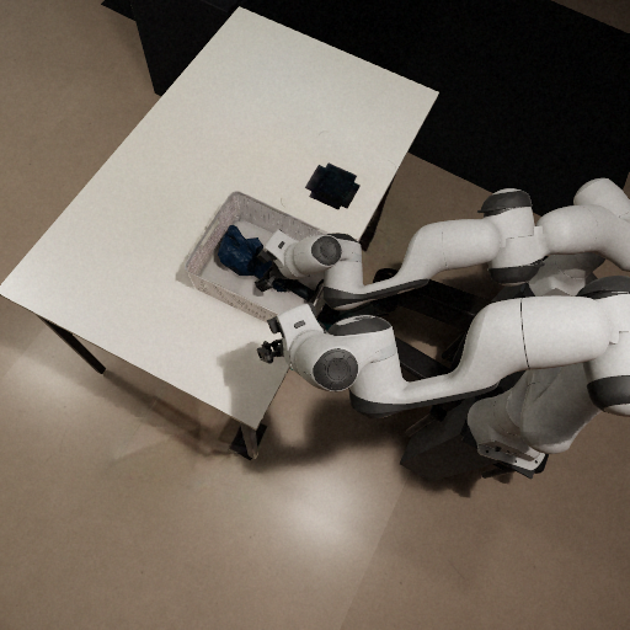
Estimate depth: the surface at (574, 526). Answer in a sentence.
The camera is 2.00 metres from the surface at (574, 526).

What is the Euclidean distance between the surface at (252, 580) and the surface at (538, 502)? Tell me briefly.
About 1.14 metres apart.

The surface at (252, 580) vs the surface at (478, 187): is the first one farther from the camera?
Nope

The surface at (432, 177) — depth? Tell me briefly.
Around 2.60 metres.

Please give distance of the surface at (478, 187) from the surface at (78, 540). Answer in a sentence.
It comes to 2.35 metres.

I want the one farther from the camera, the surface at (628, 453) or the surface at (78, 540). Answer in a sentence.
The surface at (628, 453) is more distant.

